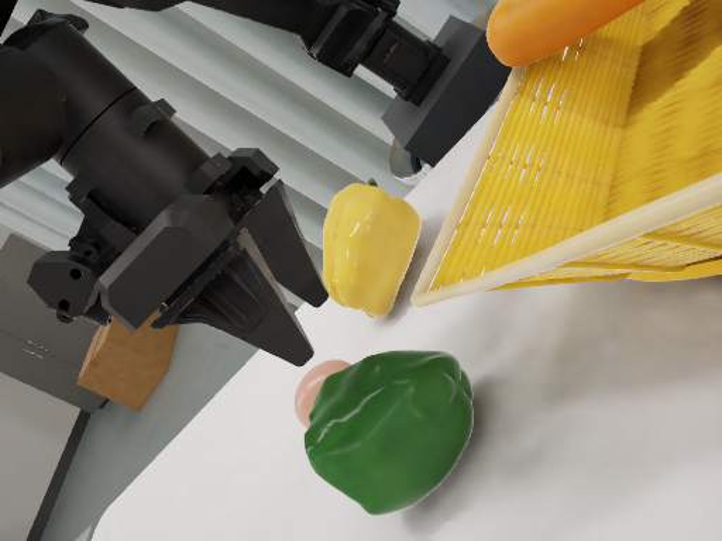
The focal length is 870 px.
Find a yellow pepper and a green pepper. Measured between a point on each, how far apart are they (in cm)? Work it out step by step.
Yellow pepper: at (378, 224), depth: about 63.7 cm
Green pepper: at (395, 444), depth: about 45.5 cm
Offset across the image: about 12.5 cm
Depth offset = 63.7 - 45.5 = 18.2 cm
Distance = sqrt(offset across the image^2 + depth offset^2) = sqrt(12.5^2 + 18.2^2) = 22.1 cm
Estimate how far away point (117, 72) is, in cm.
44.1
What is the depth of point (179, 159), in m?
0.436
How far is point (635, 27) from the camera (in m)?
0.519
